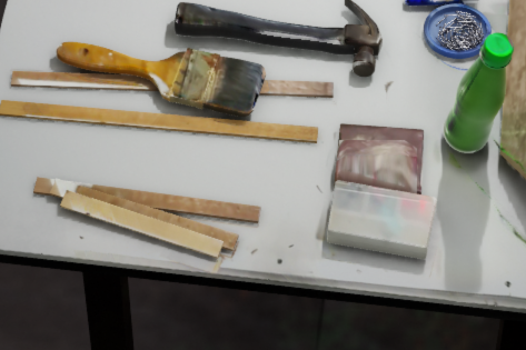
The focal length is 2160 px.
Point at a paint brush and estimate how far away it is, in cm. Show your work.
Location: (232, 96)
Opposite edges: (55, 49), (260, 91)
Size in pixels = sqrt((260 - 55)^2 + (91 - 49)^2) = 209 px
Real size ≈ 25.8 cm
Distance from the camera = focal length * real size / size in pixels = 2160 * 25.8 / 209 = 266.6 cm
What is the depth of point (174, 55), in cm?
263.7
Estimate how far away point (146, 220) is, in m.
2.484
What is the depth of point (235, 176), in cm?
253.5
